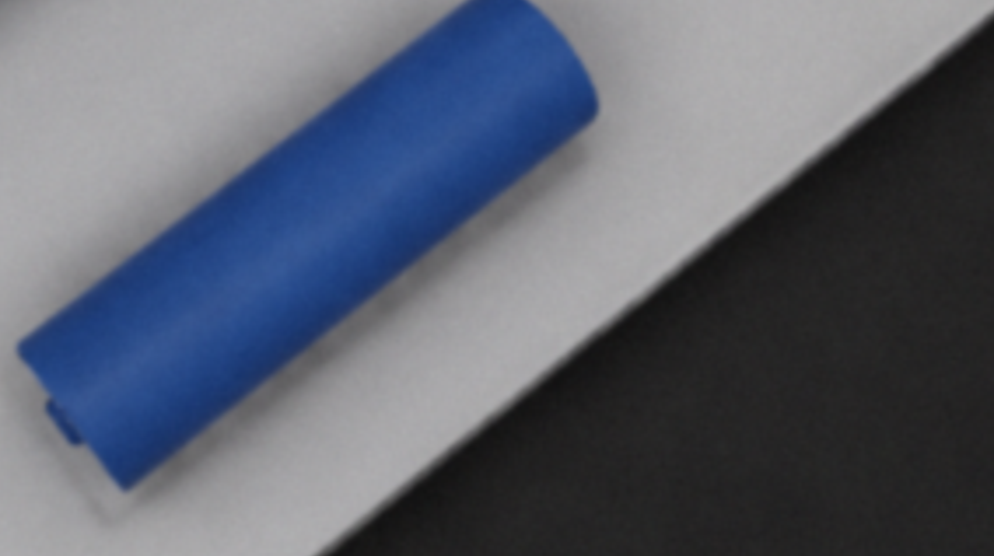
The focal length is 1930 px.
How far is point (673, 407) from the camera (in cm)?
16.5
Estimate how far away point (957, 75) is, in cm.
17.5
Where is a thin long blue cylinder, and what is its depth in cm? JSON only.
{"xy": [246, 278], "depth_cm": 14.9}
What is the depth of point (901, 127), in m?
0.174
